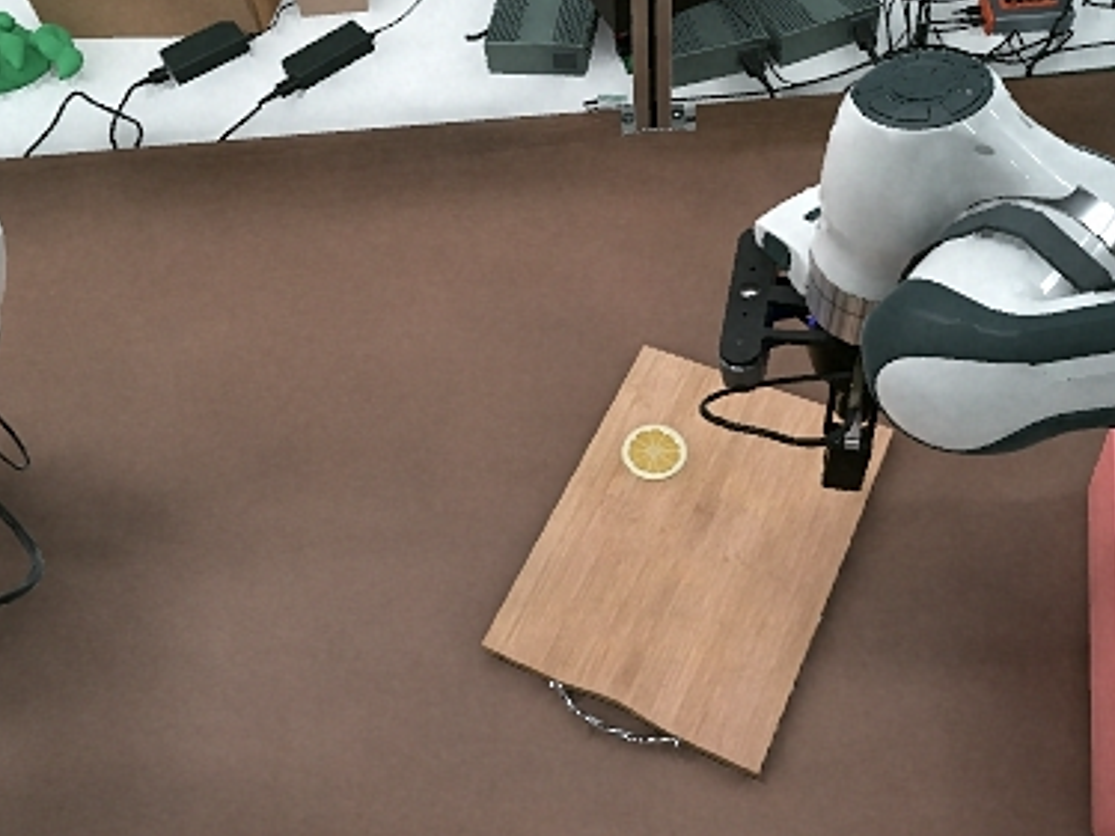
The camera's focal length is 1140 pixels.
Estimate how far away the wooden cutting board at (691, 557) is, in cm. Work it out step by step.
Real size ≈ 23.8 cm
Edge pixels: (557, 505), (823, 610)
Apparent size = √((823 - 557)² + (610 - 505)²) = 286 px
Distance = focal length × real size / apparent size = 1140 × 23.8 / 286 = 94.9 cm
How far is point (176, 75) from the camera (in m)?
1.436
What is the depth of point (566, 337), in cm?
113.4
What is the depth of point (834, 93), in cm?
127.7
